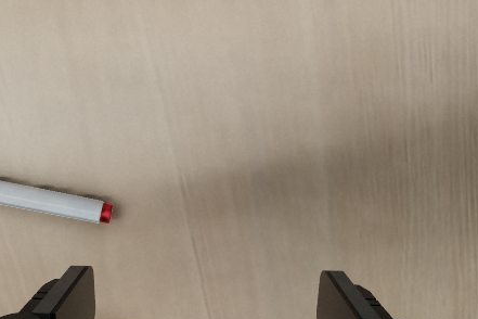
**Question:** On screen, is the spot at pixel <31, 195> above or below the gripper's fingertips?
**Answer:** Above.

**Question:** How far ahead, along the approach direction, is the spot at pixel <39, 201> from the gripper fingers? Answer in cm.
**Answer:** 8.8 cm.

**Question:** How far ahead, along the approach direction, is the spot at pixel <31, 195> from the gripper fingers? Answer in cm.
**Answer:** 8.8 cm.

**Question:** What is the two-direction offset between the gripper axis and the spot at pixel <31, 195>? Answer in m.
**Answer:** Left 0.099 m; up 0.015 m.

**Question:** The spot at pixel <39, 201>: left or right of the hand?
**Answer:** Left.

